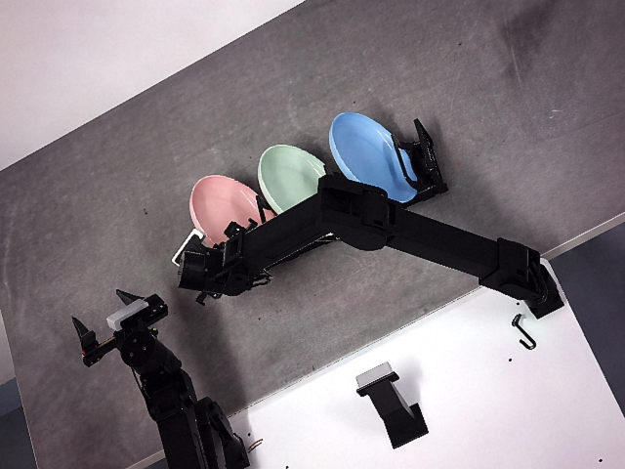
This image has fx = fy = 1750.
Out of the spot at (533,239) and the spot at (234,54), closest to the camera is the spot at (533,239).
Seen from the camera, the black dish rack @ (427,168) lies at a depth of 3.1 meters.
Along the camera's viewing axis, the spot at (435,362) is 2.9 meters out.
